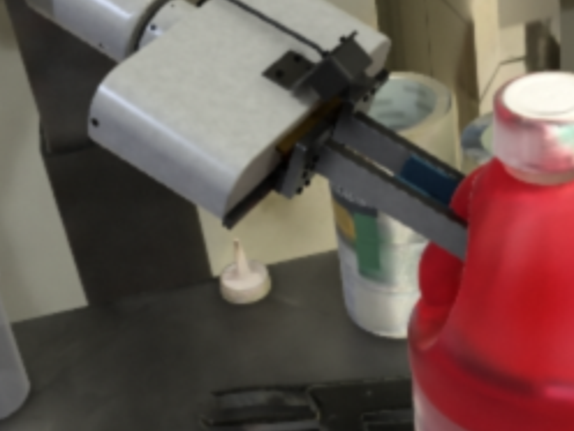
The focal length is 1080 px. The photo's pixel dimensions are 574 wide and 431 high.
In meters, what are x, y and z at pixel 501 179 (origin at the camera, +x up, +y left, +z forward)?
(0.016, -0.096, 0.506)

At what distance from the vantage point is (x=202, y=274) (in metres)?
1.15

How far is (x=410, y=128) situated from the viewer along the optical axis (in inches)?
29.44

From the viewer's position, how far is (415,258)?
80.3 cm

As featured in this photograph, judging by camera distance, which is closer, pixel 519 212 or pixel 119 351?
pixel 519 212

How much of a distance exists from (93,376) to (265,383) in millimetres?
141

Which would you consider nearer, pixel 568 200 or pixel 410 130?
pixel 568 200

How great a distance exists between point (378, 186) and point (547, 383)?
0.404 feet

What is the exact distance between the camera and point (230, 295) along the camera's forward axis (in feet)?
2.97

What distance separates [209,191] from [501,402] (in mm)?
167

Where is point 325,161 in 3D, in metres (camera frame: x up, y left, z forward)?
(0.028, -0.019, 0.559)

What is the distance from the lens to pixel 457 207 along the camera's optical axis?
0.54 metres

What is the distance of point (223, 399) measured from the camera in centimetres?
79.8

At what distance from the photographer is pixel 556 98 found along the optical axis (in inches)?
19.25

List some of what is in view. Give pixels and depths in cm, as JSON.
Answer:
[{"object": "jug cap", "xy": [545, 110], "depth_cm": 48.2}]

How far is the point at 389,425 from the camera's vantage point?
75.2cm

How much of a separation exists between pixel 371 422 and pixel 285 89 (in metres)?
0.29
